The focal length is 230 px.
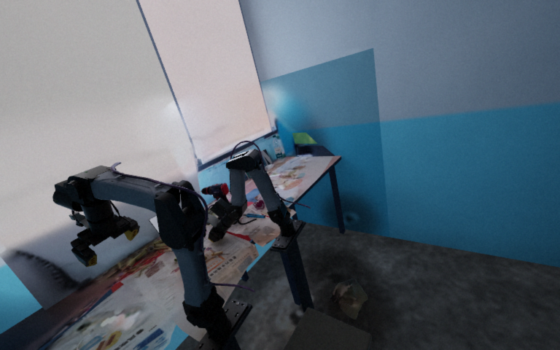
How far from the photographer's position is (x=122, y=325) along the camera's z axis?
791 mm

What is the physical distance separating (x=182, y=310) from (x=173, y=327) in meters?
0.054

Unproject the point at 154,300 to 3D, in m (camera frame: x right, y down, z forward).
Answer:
(-0.475, 0.472, 0.867)

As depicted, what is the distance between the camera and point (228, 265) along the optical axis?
0.954 metres

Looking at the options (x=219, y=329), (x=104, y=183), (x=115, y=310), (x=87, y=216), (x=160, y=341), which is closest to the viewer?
(x=104, y=183)

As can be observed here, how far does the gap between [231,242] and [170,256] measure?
30.5 centimetres

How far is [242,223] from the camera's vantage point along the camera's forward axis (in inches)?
48.35

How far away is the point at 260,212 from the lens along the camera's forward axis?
130.2 centimetres

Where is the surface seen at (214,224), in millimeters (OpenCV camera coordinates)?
(-311, 232, 1081)

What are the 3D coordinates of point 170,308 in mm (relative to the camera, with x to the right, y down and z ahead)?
(-385, 470, 811)

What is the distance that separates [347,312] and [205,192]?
1092 mm

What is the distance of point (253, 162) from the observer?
2.888 feet

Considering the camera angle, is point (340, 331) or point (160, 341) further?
point (340, 331)

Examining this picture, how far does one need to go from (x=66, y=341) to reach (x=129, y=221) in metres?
0.544

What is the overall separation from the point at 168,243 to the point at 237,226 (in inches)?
28.85

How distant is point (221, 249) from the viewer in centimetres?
106.7

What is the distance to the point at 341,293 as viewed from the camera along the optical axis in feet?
4.845

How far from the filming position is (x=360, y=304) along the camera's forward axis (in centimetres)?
141.5

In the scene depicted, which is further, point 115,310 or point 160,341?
point 115,310

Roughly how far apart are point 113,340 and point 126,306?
0.451ft

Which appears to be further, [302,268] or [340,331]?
[302,268]

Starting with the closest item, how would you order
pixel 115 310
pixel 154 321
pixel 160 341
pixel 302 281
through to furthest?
pixel 160 341, pixel 154 321, pixel 115 310, pixel 302 281

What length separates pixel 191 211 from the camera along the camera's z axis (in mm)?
534
